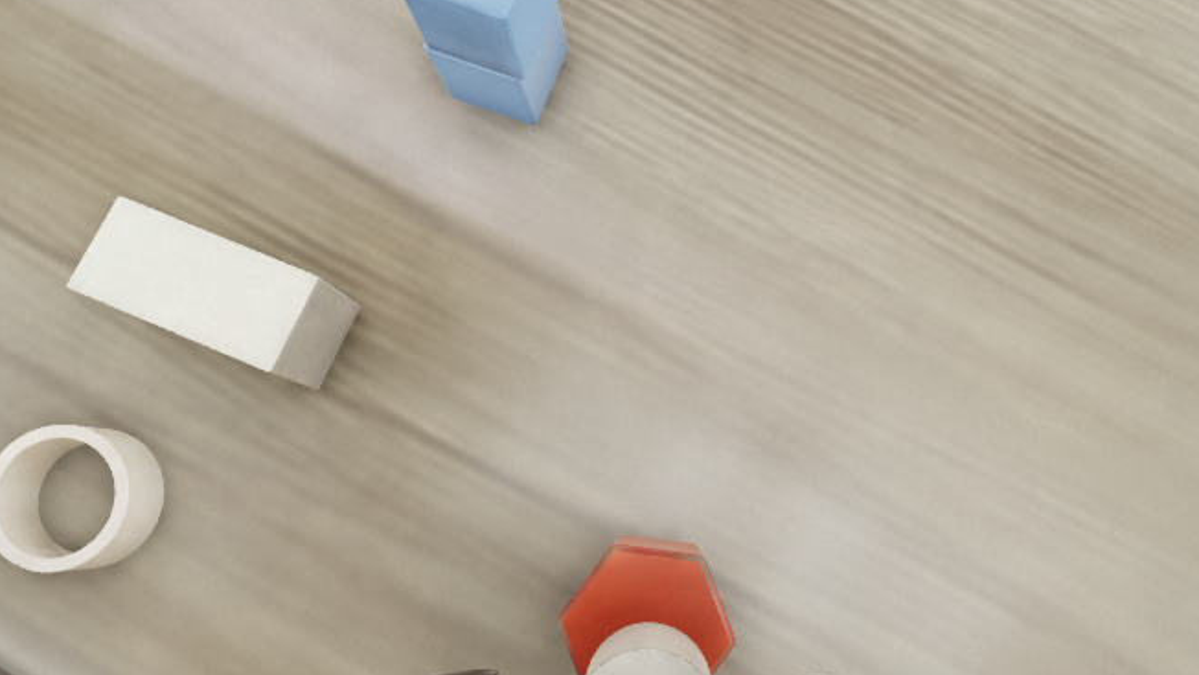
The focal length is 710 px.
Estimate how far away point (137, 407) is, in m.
0.213
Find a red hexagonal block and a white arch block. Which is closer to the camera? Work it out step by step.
Red hexagonal block: at (683, 578), depth: about 16.7 cm
White arch block: at (125, 276), depth: about 19.0 cm
Comparison: 16.7 < 19.0
Closer to the camera: red hexagonal block
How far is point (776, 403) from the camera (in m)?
0.213
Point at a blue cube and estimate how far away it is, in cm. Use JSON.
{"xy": [515, 92], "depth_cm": 20.7}
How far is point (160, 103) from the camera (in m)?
0.226
